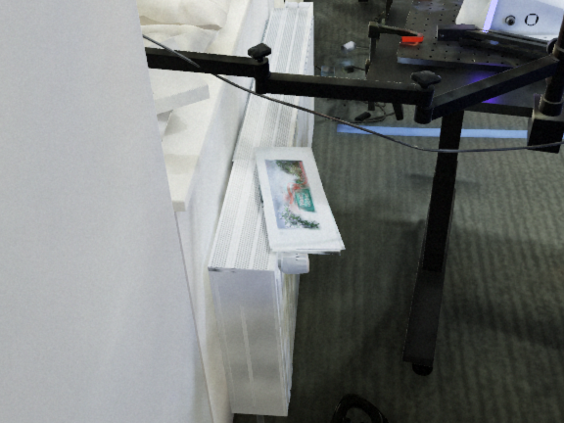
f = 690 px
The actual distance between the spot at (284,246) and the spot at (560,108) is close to 0.5 m.
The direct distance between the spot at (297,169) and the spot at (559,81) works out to 0.5 m.
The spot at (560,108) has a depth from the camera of 1.1 m.
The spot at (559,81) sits 1.1 m from the camera.
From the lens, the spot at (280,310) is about 1.2 m away.
